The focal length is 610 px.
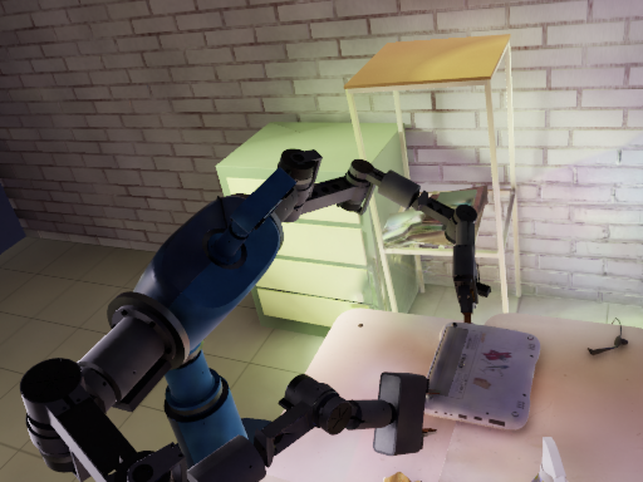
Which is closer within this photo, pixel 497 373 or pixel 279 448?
pixel 279 448

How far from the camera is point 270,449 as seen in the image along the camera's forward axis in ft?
2.936

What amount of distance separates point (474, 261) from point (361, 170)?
1.332 feet

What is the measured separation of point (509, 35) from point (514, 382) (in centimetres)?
125.2

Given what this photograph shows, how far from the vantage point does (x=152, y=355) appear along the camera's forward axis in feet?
3.368

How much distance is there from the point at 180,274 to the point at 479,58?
121.4 centimetres

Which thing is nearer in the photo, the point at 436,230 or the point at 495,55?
the point at 495,55

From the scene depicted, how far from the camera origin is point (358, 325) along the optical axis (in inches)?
60.29

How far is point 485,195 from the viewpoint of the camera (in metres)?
2.288

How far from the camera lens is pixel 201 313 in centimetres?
105.0

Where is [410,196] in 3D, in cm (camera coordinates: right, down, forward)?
(23.0, -11.6, 157.7)

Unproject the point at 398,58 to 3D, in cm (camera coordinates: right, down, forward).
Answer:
(25.1, -59.4, 197.1)

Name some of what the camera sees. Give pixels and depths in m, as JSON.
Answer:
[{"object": "grey laptop battery", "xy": [450, 363], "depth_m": 1.252}, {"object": "white laptop", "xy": [471, 398], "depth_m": 1.168}]

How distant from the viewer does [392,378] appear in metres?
1.055

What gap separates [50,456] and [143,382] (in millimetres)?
180

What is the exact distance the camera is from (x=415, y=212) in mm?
2165

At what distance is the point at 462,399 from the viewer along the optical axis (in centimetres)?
116.9

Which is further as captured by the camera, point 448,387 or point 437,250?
point 437,250
